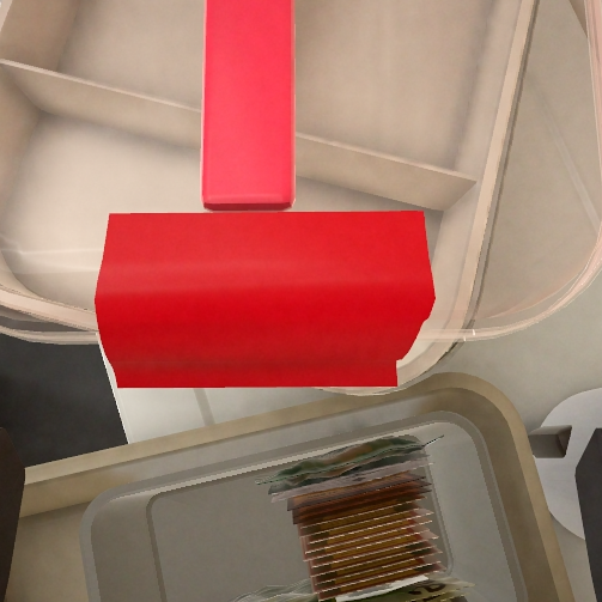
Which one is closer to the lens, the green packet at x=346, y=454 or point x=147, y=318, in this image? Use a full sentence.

Of the green packet at x=346, y=454 and point x=147, y=318, the shallower in depth is point x=147, y=318.

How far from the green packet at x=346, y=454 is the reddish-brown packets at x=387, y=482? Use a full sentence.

The straight-line distance between the reddish-brown packets at x=387, y=482 and the green packet at x=346, y=454 is 0.7 inches.

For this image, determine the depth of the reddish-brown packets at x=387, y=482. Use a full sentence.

From the look of it, the reddish-brown packets at x=387, y=482 are 10.0 inches from the camera.

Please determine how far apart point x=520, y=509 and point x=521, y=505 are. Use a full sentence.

The 3D distance between point x=520, y=509 and point x=521, y=505 comes to 0.1 inches.

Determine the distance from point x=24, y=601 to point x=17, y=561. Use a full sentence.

Point x=17, y=561 lies at a distance from point x=24, y=601 of about 0.7 inches.

